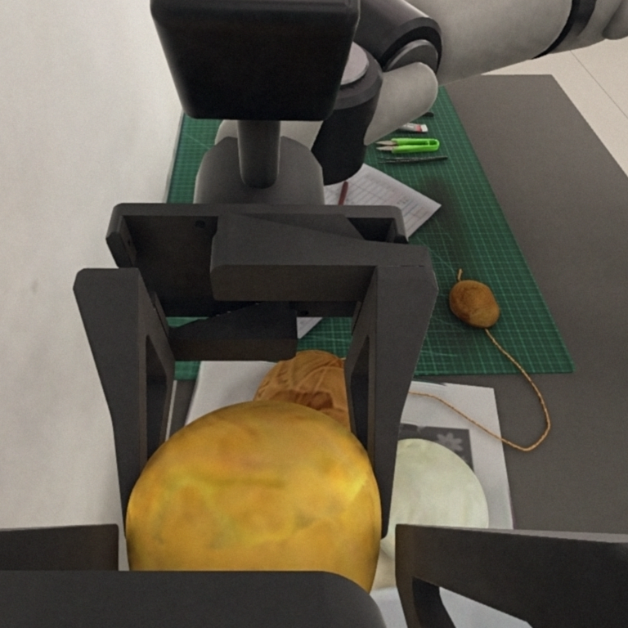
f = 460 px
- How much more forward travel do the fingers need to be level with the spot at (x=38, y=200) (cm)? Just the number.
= 18.7
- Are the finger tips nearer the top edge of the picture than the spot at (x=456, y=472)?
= nope
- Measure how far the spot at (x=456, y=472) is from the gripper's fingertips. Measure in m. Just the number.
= 0.297
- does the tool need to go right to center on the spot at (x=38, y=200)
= nope
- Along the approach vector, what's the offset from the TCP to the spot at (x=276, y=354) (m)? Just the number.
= 0.081
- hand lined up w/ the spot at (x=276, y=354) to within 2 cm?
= nope
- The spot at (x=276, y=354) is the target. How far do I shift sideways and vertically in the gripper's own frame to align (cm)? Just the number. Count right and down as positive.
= (0.4, -4.4)
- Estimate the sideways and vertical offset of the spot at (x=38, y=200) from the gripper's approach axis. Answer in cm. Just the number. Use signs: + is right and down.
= (-15.6, -14.1)
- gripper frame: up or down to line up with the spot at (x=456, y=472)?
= down
